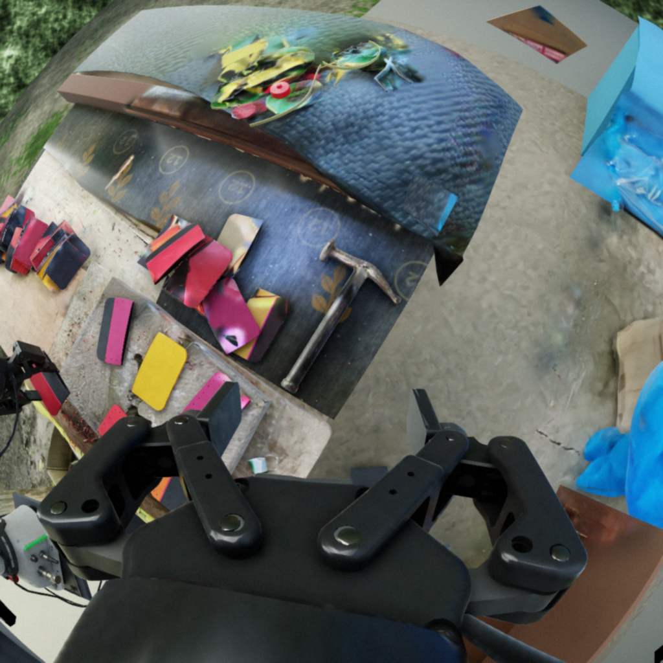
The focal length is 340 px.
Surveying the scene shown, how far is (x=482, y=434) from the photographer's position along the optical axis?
3.842 feet

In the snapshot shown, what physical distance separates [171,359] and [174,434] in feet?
1.425

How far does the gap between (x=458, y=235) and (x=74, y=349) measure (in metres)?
0.725

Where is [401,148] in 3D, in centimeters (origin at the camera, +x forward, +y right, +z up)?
(50.1, 11.5, 30.3)

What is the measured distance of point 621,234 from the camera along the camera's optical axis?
1.198 meters

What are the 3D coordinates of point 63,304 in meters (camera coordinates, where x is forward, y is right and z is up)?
(0.579, -0.581, 0.058)

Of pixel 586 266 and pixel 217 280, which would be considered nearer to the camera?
pixel 217 280

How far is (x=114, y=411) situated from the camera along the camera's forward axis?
0.490 m

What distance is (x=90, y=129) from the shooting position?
2.138 feet

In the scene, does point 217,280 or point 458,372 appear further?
point 458,372

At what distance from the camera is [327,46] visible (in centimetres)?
55.0

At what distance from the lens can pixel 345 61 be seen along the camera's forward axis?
51.7cm

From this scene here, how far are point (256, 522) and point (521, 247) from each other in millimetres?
1502

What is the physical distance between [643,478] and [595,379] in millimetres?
572

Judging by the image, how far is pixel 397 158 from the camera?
0.500 m

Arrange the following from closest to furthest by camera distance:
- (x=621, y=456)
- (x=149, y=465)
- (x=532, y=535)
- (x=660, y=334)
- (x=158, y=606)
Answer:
1. (x=158, y=606)
2. (x=532, y=535)
3. (x=149, y=465)
4. (x=621, y=456)
5. (x=660, y=334)

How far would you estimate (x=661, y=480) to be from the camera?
1.889 feet
